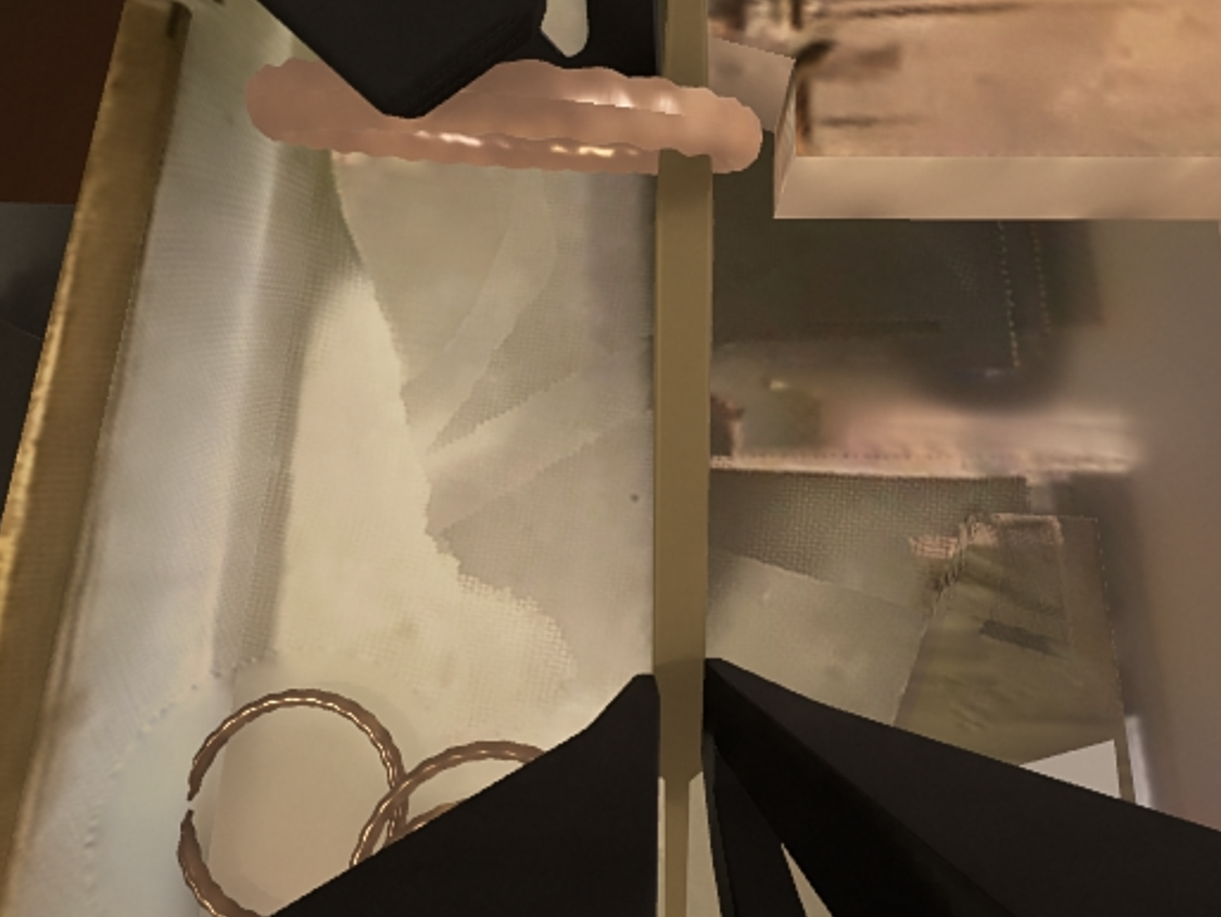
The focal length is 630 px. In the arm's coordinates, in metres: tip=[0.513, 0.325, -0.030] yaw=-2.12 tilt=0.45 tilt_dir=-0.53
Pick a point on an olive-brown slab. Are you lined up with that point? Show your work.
Olive-brown slab: at (1039, 616)
Going straight down, the gripper lands at: (658, 669)
Gap right in the picture ≈ 0.094 m
Gap up in the picture ≈ 0.014 m
Picture right, in the arm's axes = (cos(yaw), sin(yaw)) = (cos(-2.12), sin(-2.12)) = (-0.522, -0.853)
Picture up, in the arm's axes = (-sin(yaw), cos(yaw)) = (0.853, -0.522)
Move = gap right * picture right + gap up * picture up = 0.094 * (-0.522, -0.853) + 0.014 * (0.853, -0.522) = (-0.037, -0.087) m
New position = tip + move = (0.513, 0.325) + (-0.037, -0.087) = (0.476, 0.238) m
Distance to move = sqrt((-0.037)^2 + (-0.087)^2) = 0.095 m
Lined up (within 0.02 m)? 0.095 >= 0.02, so no
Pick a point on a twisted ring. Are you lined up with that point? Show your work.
Twisted ring: at (447, 759)
Going straight down, the gripper lands at: (658, 669)
Gap right in the picture ≈ -0.049 m
Gap up in the picture ≈ -0.018 m
Picture right, in the arm's axes = (cos(yaw), sin(yaw)) = (cos(-2.12), sin(-2.12)) = (-0.522, -0.853)
Picture up, in the arm's axes = (-sin(yaw), cos(yaw)) = (0.853, -0.522)
Move = gap right * picture right + gap up * picture up = -0.049 * (-0.522, -0.853) + (-0.018) * (0.853, -0.522) = (0.010, 0.051) m
New position = tip + move = (0.513, 0.325) + (0.010, 0.051) = (0.523, 0.376) m
Distance to move = sqrt(0.010^2 + 0.051^2) = 0.052 m
Lined up (within 0.02 m)? 0.052 >= 0.02, so no
